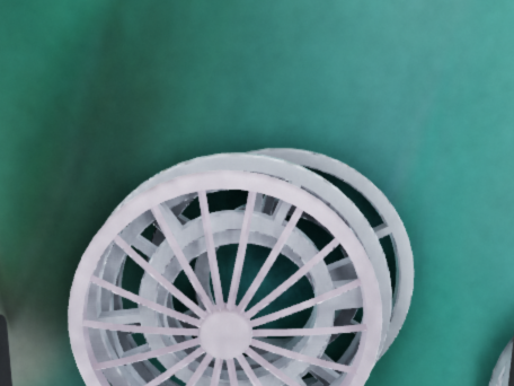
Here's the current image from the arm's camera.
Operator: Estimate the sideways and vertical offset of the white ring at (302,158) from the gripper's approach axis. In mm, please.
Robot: Move the gripper 9 mm to the right and 25 mm up.
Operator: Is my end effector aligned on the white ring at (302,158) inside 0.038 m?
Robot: yes
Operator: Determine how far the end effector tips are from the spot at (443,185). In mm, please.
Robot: approx 52 mm
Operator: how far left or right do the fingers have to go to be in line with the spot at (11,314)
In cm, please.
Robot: Approximately 5.0 cm to the left.
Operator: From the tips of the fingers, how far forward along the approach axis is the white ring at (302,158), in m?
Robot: Roughly 0.026 m ahead of the tips.
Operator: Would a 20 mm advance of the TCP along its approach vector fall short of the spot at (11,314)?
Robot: yes
